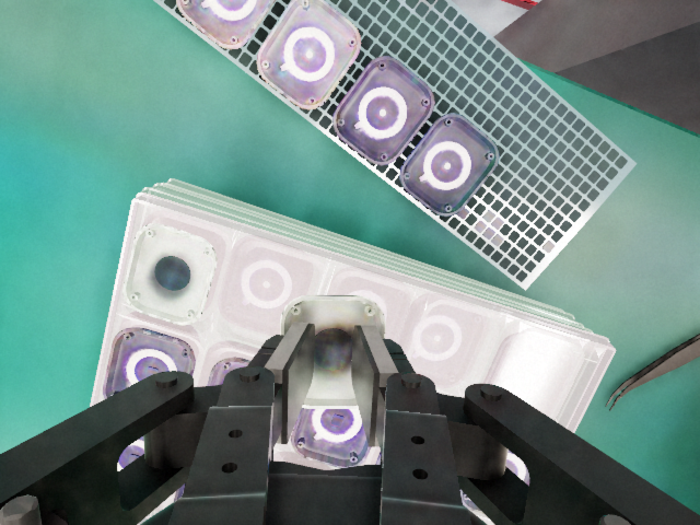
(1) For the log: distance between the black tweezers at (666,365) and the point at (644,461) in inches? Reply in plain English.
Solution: Measured in 3D, the distance from the black tweezers at (666,365) to the point at (644,461) is 2.6in.
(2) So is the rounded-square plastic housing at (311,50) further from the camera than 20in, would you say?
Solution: No.
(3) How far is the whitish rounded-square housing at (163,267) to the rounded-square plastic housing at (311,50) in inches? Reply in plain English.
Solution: The estimated distance from the rounded-square plastic housing at (311,50) to the whitish rounded-square housing at (163,267) is 4.7in.
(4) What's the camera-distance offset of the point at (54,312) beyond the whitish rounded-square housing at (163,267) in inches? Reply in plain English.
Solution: From the viewpoint, the point at (54,312) is farther than the whitish rounded-square housing at (163,267) by approximately 2.0in.
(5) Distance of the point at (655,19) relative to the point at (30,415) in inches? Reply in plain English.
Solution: The 3D distance between the point at (30,415) and the point at (655,19) comes to 18.8in.
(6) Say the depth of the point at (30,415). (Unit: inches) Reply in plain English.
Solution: From the viewpoint of this photo, the point at (30,415) is 10.5in away.
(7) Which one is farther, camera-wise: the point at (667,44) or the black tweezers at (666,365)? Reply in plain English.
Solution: Checking the point at (667,44) against the black tweezers at (666,365), the farther from the camera turns out to be the point at (667,44).
